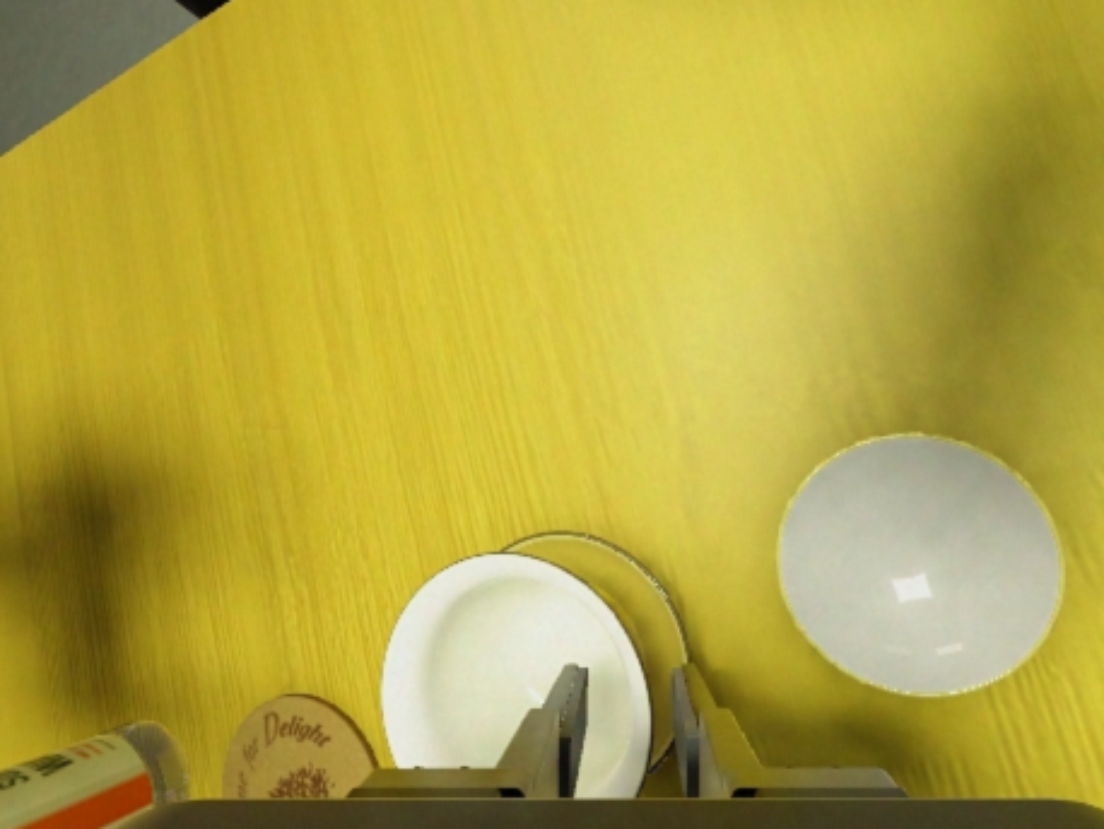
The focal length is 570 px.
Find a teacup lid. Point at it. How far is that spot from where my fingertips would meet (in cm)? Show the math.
Where the fingertips would meet: pixel (629, 696), depth ≈ 17.6 cm
Teacup lid: pixel (950, 536), depth ≈ 17.1 cm
Forward = object depth - fingertip depth = 17.1 - 17.6 = -0.5 cm
Right of the fingertips ≈ 9.7 cm
Down from the fingertips ≈ -5.0 cm
Straight-line distance = √(forward² + right² + down²) = √((-0.5)² + 9.7² + (-5.0)²) = 10.9 cm
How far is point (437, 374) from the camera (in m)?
0.253
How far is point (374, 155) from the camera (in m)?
0.269
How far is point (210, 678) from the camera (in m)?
0.286
